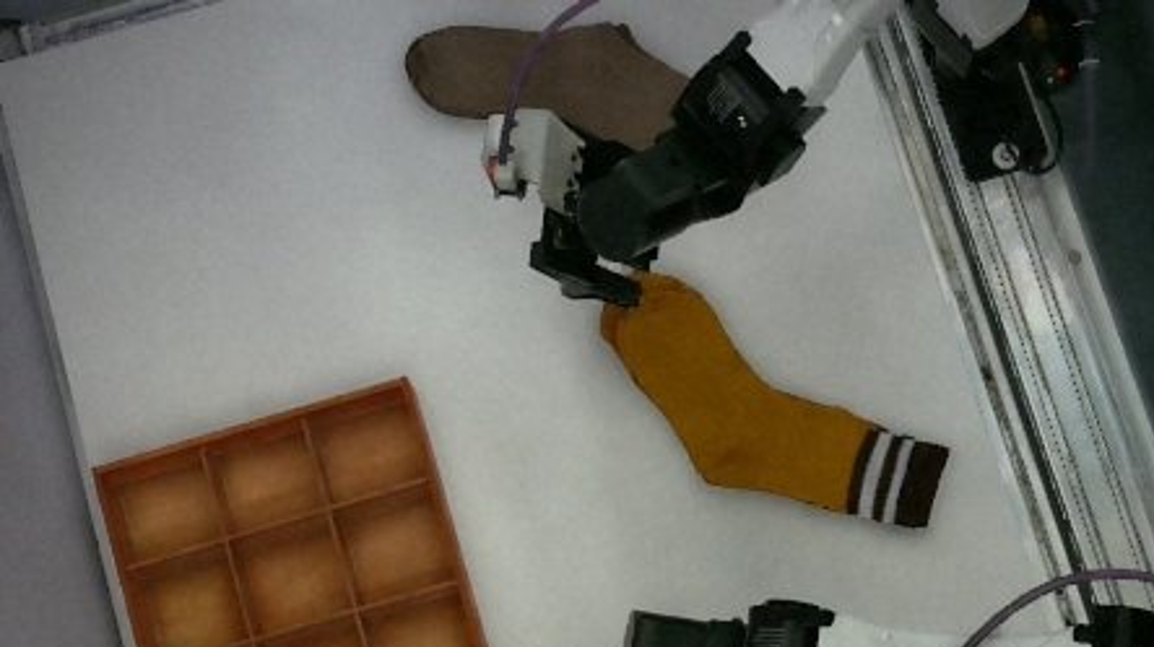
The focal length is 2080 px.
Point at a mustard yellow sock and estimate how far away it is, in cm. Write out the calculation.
Pixel: (744, 435)
Endpoints: (600, 323), (926, 527)
Size in the image = √((926 - 600)² + (527 - 323)²) = 385 px
True size ≈ 31.0 cm
Distance from the camera = focal length · true size / size in the image = 2080 · 31.0 / 385 = 167.5 cm
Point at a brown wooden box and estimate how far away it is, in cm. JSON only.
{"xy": [274, 552], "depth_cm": 167.1}
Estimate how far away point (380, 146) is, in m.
1.75
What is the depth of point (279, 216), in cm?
173.7
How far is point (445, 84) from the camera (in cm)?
174.2
